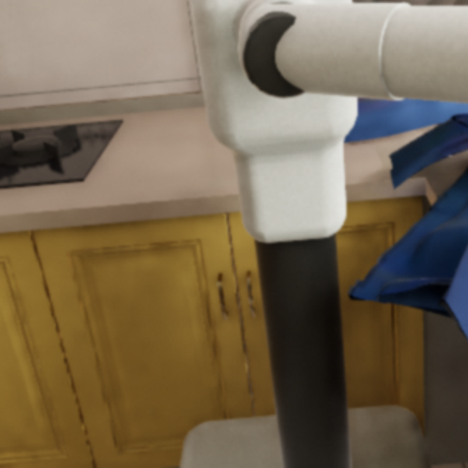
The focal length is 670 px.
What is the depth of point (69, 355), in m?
1.482
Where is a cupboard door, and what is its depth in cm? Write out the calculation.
Location: (148, 349)
Edge pixels: (65, 353), (242, 329)
Span in the image = √((242 - 65)² + (353 - 329)²) = 179 px
Actual span ≈ 39.8 cm
Depth = focal length × actual span / span in the image = 670 × 39.8 / 179 = 149.0 cm
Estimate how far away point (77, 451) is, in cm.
159.4
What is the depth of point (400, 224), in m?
1.370
